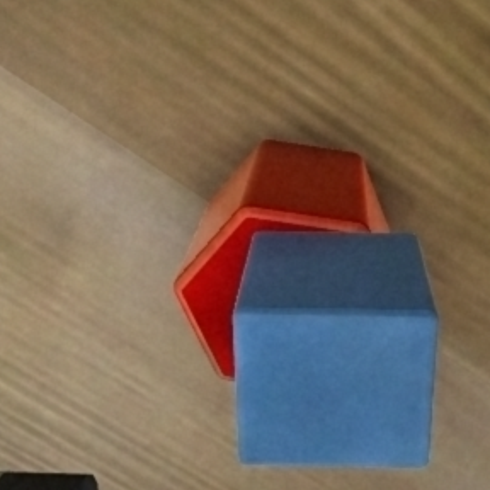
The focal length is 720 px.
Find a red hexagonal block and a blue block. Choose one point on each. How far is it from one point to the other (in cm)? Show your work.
Red hexagonal block: pixel (273, 186), depth ~ 13.7 cm
Blue block: pixel (329, 388), depth ~ 10.5 cm
Difference across the image ~ 3.0 cm
Depth difference = 13.7 - 10.5 = 3.2 cm
Distance = sqrt(difference across the image**2 + depth difference**2) = sqrt(3.0**2 + 3.2**2) = 4.4 cm
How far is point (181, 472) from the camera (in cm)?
19.7
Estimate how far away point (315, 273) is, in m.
0.112
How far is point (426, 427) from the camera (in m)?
0.107
